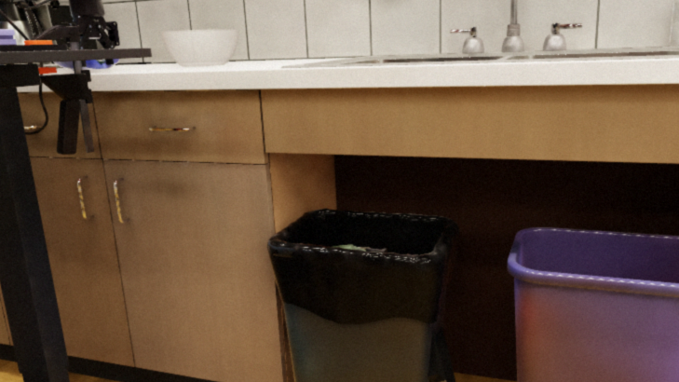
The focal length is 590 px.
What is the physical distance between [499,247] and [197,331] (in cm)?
78.9

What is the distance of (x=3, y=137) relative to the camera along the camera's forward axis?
1.056 meters

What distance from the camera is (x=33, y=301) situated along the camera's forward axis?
1.125m

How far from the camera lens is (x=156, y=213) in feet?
4.611

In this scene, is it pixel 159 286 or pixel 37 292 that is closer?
pixel 37 292

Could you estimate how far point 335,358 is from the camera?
1.278 meters

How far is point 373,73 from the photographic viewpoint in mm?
1096

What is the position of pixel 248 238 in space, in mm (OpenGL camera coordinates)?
(-204, -108, -1329)

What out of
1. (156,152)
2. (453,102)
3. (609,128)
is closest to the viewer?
(609,128)

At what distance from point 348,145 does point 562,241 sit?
20.38 inches

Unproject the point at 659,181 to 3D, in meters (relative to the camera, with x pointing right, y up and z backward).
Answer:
(0.738, 0.022, -1.345)

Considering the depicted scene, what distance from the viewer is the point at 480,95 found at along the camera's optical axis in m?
1.069

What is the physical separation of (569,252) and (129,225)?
1.026 meters

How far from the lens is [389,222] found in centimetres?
141.2

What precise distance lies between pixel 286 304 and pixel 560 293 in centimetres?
56.7

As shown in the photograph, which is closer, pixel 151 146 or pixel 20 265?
pixel 20 265

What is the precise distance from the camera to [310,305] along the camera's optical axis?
1252mm
